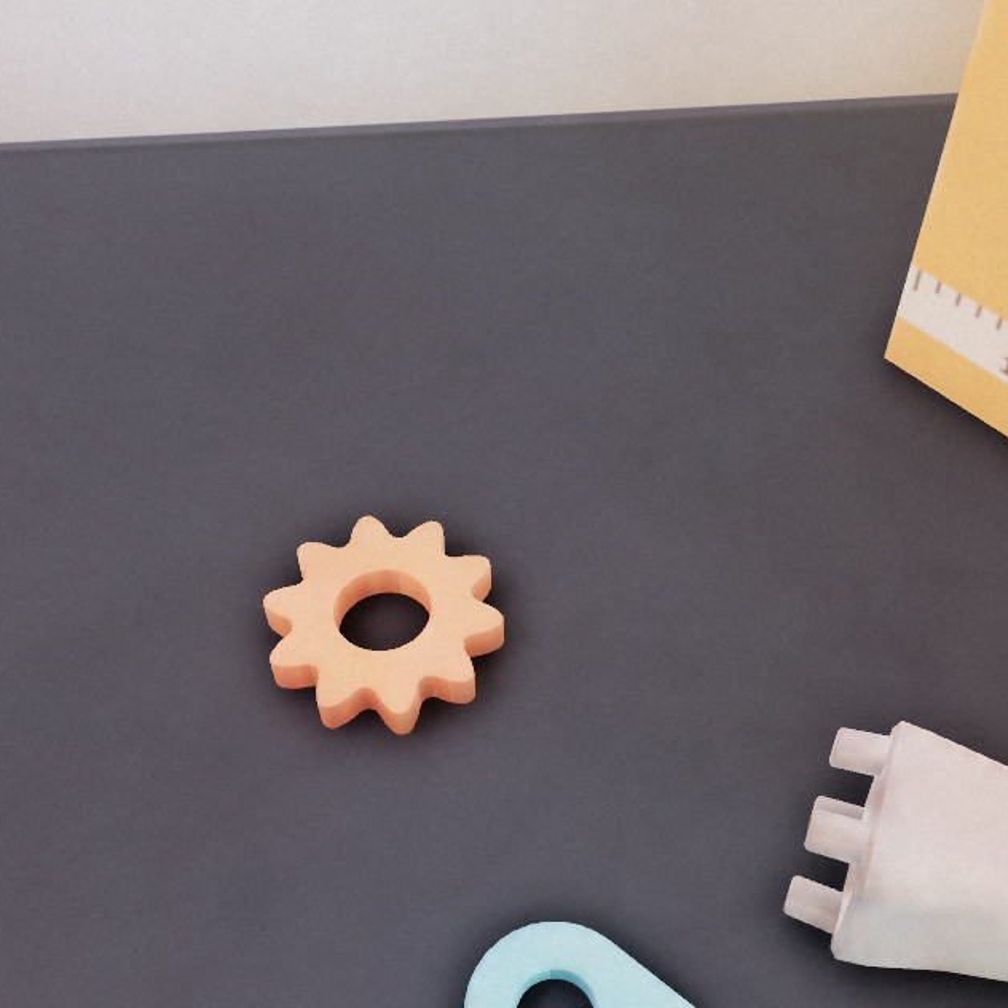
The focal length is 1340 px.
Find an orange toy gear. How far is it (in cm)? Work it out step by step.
Position in the image: (413, 570)
Edges: (266, 616), (503, 634)
Apparent size = sqrt((503 - 266)^2 + (634 - 616)^2) = 238 px
Physical size: about 5.4 cm
Depth = focal length * physical size / apparent size = 1340 * 5.4 / 238 = 30.4 cm
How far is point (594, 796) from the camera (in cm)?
28.6
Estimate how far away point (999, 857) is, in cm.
24.2
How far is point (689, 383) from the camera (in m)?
0.362
